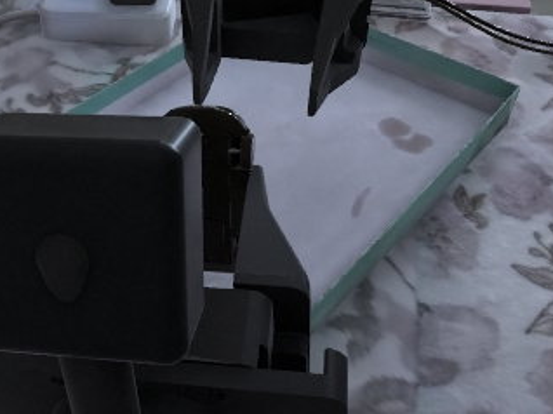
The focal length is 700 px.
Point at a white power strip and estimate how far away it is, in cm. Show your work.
Location: (96, 14)
Endpoints: (38, 11), (175, 15)
Size in the image = sqrt((175 - 38)**2 + (15 - 11)**2) = 137 px
Actual size ~ 12.2 cm
Depth = focal length * actual size / size in the image = 700 * 12.2 / 137 = 62.3 cm
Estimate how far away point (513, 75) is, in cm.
59.4
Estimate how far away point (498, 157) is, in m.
0.52
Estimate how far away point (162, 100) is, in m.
0.57
